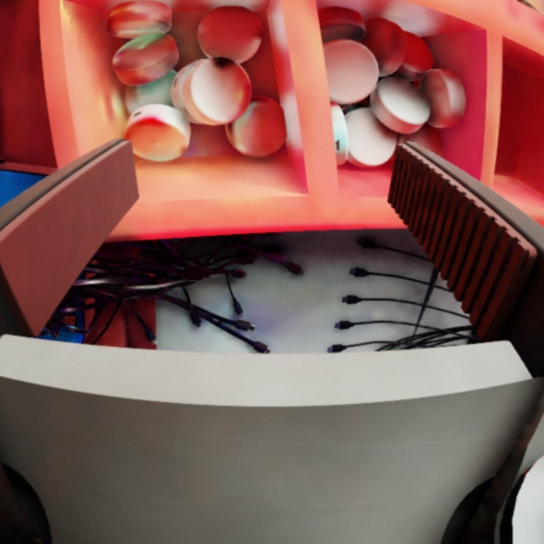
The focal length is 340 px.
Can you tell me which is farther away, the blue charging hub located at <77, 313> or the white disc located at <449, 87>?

blue charging hub

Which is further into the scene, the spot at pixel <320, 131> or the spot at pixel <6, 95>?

spot at pixel <6, 95>

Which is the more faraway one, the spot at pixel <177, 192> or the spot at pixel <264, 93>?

spot at pixel <264, 93>

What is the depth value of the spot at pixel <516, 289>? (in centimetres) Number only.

4.9

